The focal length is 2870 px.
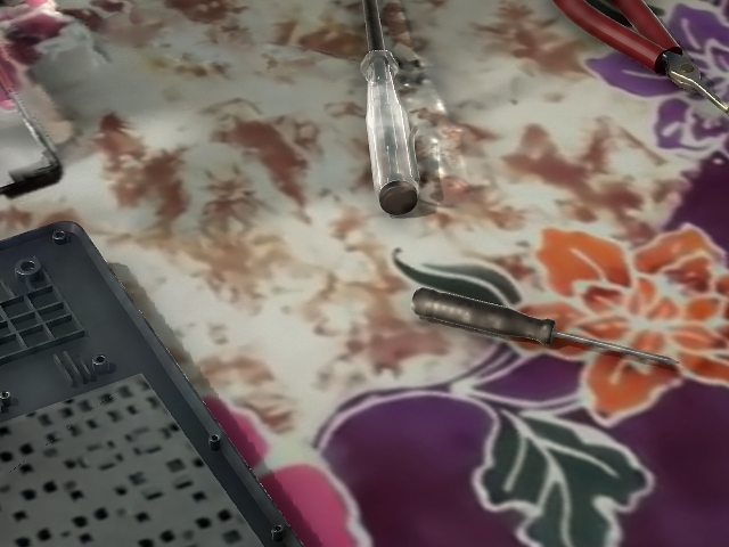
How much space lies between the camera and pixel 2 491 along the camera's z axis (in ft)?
3.010

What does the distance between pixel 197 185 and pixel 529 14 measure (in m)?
0.165

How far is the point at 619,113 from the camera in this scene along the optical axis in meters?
1.092

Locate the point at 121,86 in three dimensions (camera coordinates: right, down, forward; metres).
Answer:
(-0.094, -0.072, 1.106)

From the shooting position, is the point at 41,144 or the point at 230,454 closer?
the point at 230,454

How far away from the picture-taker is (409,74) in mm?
1110

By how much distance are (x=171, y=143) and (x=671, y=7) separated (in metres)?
0.212

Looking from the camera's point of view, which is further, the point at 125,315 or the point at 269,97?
the point at 269,97

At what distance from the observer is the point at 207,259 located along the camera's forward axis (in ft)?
3.381

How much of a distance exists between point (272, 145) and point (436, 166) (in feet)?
0.206

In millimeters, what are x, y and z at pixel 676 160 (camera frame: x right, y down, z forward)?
(116, -42, 1071)

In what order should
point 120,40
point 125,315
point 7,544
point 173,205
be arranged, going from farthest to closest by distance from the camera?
point 120,40, point 173,205, point 125,315, point 7,544

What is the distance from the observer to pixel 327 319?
39.61 inches

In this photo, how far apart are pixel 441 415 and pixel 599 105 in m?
0.180

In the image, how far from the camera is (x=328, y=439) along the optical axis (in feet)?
3.156

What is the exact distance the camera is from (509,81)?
1.107 meters

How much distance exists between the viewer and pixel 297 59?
1118mm
